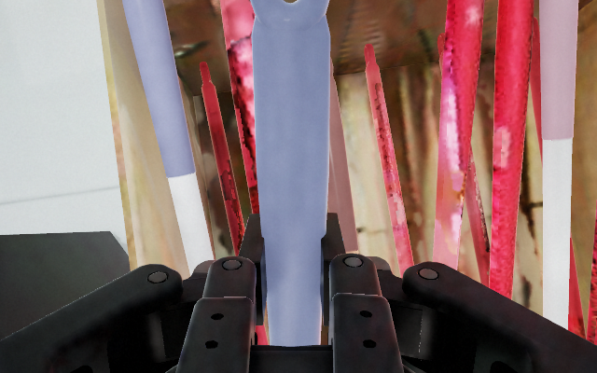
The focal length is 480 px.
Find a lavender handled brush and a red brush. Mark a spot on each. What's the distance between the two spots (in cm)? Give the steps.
Lavender handled brush: at (154, 78), depth ≈ 26.1 cm
Red brush: at (519, 43), depth ≈ 28.2 cm
Gap in the image plane ≈ 21.2 cm
Depth gap = 28.2 - 26.1 = 2.1 cm
Distance = √(gap in the image plane² + depth gap²) = √(21.2² + 2.1²) = 21.3 cm
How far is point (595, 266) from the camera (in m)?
0.33
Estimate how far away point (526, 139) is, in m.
0.53
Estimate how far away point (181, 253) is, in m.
0.35
